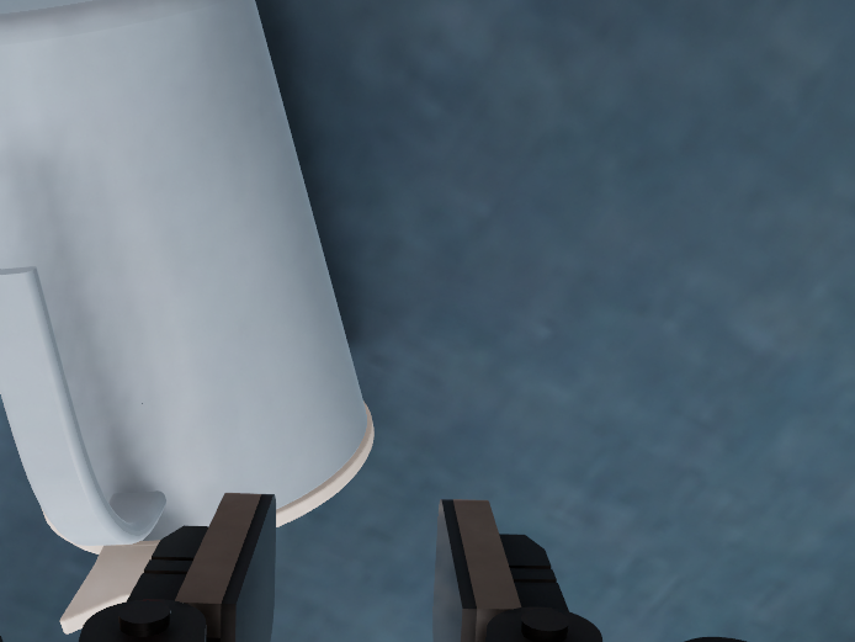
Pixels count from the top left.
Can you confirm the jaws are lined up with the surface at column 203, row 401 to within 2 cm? No
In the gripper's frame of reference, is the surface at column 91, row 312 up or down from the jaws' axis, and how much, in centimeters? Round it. The up/down offset of the surface at column 91, row 312 from the tool axis, in the end effector's frame, is 2 cm up.
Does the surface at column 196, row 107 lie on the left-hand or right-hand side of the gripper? left
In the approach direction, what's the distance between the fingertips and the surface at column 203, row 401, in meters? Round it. I'd say 0.08 m.
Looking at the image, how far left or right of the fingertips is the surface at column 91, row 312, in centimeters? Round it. Roughly 5 cm to the left for the surface at column 91, row 312.
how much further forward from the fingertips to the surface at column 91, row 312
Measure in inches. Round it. The surface at column 91, row 312: 3 in.
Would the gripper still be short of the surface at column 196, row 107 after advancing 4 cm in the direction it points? Yes
